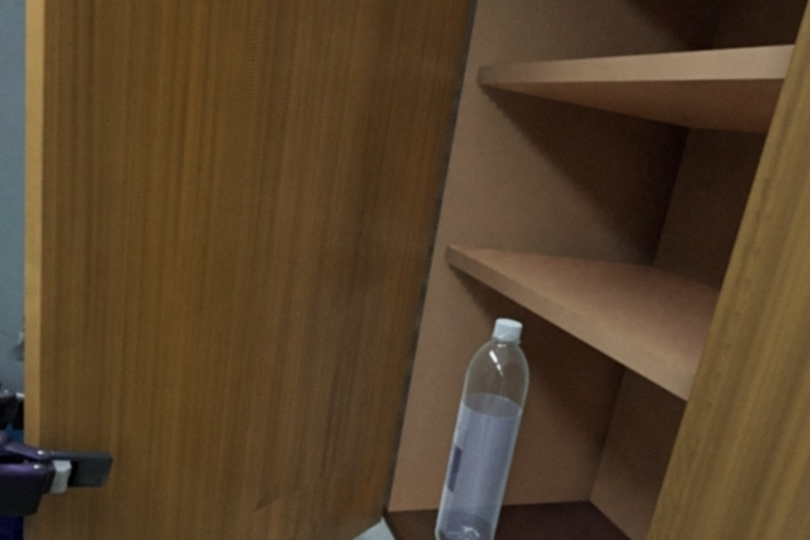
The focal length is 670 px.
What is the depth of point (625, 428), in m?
0.941
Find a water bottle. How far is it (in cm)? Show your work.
Pixel: (474, 448)
Edge pixels: (453, 441), (512, 453)
Apparent size = √((512 - 453)² + (453 - 441)²) = 60 px
Physical size ≈ 7.0 cm
Depth = focal length × physical size / apparent size = 670 × 7.0 / 60 = 78.2 cm
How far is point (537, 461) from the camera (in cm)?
94.9
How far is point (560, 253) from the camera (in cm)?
85.3
